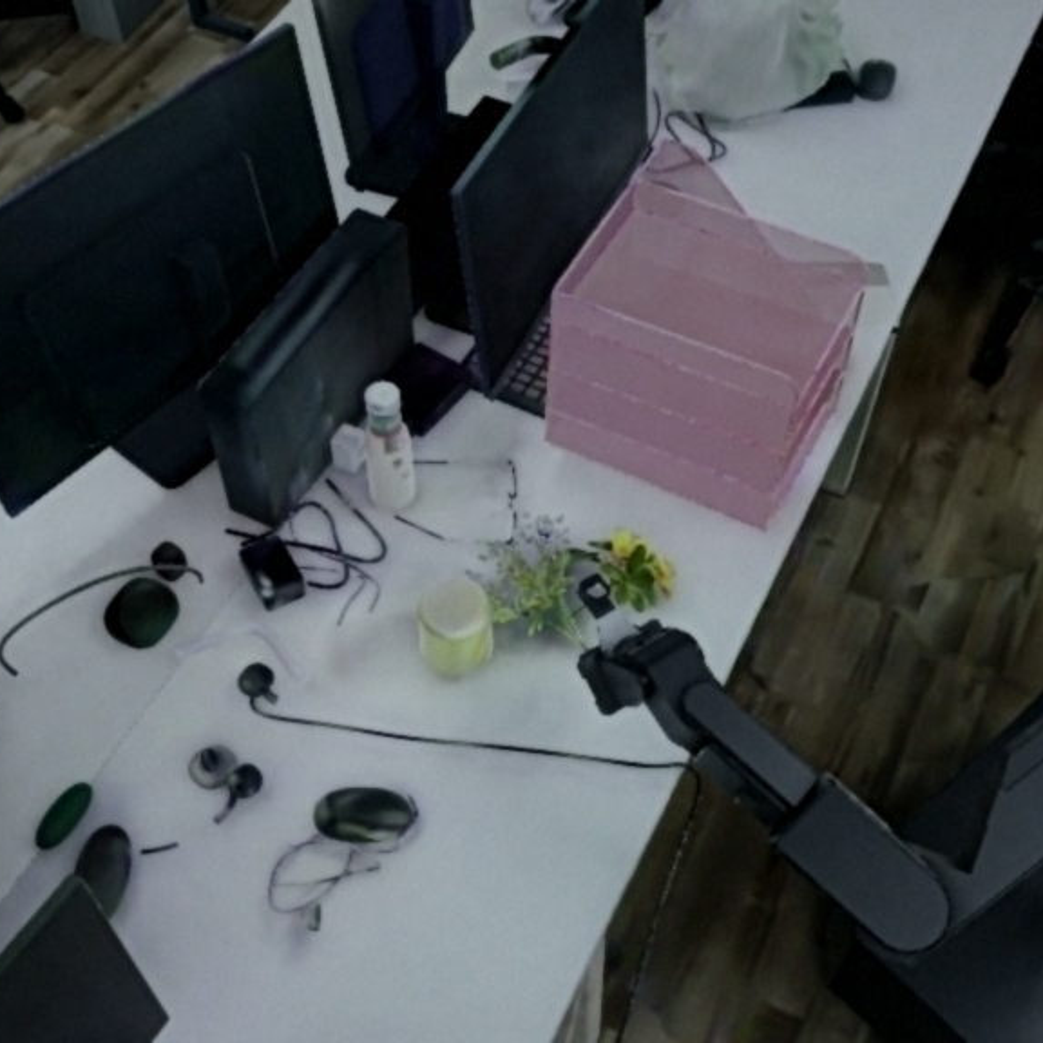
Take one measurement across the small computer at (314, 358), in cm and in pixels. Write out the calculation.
Actual span ≈ 38.0 cm
Endpoints: (222, 477), (407, 240)
Span in the image = sqrt((407 - 222)^2 + (477 - 240)^2) = 301 px
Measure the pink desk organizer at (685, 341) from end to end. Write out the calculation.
Actual span ≈ 36.0 cm
Endpoints: (623, 472), (769, 223)
Span in the image = sqrt((769 - 623)^2 + (472 - 223)^2) = 289 px
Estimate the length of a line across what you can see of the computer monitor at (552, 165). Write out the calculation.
Actual span ≈ 49.1 cm
Endpoints: (451, 329), (644, 17)
Span in the image = sqrt((644 - 451)^2 + (329 - 17)^2) = 367 px
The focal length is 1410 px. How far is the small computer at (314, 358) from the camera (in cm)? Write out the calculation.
Distance = focal length * actual span / span in the image = 1410 * 38.0 / 301 = 178.0 cm
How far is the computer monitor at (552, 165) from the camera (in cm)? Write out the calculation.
Distance = focal length * actual span / span in the image = 1410 * 49.1 / 367 = 188.6 cm
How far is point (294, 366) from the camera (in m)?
1.643
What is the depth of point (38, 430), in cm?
165.0
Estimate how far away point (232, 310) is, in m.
1.787
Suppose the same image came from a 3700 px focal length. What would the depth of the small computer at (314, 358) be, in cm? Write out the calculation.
Distance = focal length * actual span / span in the image = 3700 * 38.0 / 301 = 467.1 cm
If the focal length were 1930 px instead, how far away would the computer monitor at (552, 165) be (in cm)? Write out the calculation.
Distance = focal length * actual span / span in the image = 1930 * 49.1 / 367 = 258.2 cm
